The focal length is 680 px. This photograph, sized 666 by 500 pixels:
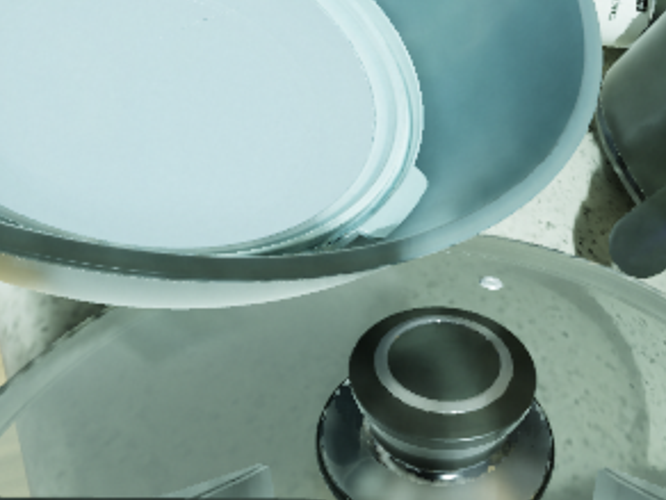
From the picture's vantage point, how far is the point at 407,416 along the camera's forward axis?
0.501ft

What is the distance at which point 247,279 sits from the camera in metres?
0.15

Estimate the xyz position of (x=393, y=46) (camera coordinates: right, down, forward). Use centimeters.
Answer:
(3.2, -10.0, 32.8)

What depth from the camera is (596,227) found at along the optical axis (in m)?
0.37

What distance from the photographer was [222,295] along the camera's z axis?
177 mm

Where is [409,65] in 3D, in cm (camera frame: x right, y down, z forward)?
(3.8, -8.8, 31.7)

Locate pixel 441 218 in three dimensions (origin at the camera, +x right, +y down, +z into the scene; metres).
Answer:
(0.040, -0.012, 0.237)

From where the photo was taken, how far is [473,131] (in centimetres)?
27.9

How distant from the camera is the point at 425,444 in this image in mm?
150

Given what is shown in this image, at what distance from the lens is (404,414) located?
0.15 metres

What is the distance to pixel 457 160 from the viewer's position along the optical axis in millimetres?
274

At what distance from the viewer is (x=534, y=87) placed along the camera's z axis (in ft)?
0.84
